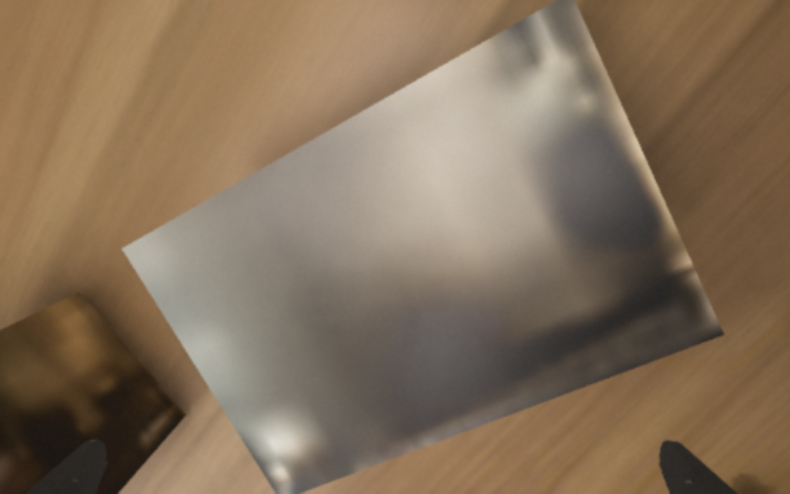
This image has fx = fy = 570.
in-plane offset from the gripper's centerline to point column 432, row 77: right: 1 cm, up: 5 cm
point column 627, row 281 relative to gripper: right: 6 cm, up: 1 cm, forward: 4 cm
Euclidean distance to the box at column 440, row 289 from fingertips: 5 cm
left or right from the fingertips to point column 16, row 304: left
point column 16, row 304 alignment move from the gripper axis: left: 20 cm, down: 8 cm
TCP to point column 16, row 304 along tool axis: 16 cm
